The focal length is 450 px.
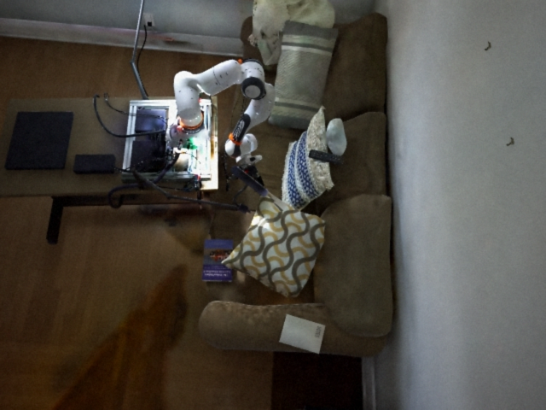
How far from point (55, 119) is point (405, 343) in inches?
84.52

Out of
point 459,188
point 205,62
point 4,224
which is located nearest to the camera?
point 459,188

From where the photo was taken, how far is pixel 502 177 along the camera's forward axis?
4.211 feet

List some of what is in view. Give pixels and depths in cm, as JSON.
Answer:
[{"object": "white notepad", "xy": [296, 333], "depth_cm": 207.4}, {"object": "black remote control", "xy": [317, 156], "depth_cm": 233.9}, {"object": "grey striped pillow", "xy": [292, 100], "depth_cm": 278.5}]

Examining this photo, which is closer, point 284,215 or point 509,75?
point 509,75

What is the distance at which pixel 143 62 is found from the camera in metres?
3.633

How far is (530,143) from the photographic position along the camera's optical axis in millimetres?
1154

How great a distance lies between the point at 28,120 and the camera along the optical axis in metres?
2.475

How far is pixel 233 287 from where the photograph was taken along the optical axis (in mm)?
2410

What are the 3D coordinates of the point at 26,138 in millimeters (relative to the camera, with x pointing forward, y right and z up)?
(2424, -1319, 354)

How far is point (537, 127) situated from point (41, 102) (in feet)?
8.088

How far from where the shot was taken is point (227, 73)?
200.6cm

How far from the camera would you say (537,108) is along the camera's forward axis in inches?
44.64

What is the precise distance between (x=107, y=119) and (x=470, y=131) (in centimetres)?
189.8

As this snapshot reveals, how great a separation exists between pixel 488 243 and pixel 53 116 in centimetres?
225.9

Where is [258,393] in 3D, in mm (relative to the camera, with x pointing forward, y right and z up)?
(2642, -82, -1099)

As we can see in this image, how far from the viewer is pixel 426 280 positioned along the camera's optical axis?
1830 millimetres

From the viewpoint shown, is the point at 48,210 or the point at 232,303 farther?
the point at 48,210
